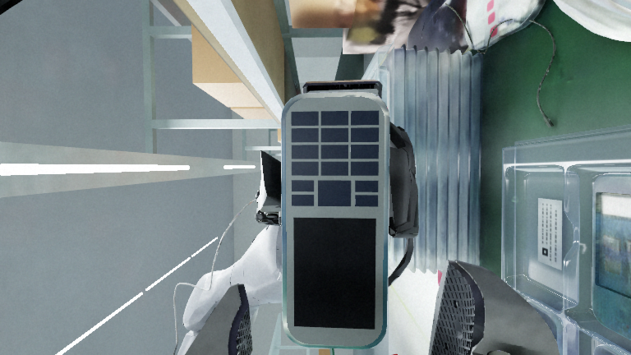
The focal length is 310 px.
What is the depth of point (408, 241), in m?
0.253
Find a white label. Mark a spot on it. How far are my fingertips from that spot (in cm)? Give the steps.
Where the fingertips would meet: at (339, 286), depth ~ 13.1 cm
White label: at (551, 228), depth ~ 33.0 cm
Ahead = object depth - fingertip depth = 33.0 - 13.1 = 19.9 cm
Right of the fingertips ~ 24.0 cm
Down from the fingertips ~ 0.8 cm
Straight-line distance = sqrt(ahead**2 + right**2 + down**2) = sqrt(19.9**2 + 24.0**2 + 0.8**2) = 31.2 cm
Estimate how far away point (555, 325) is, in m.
0.311
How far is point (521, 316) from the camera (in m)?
0.081
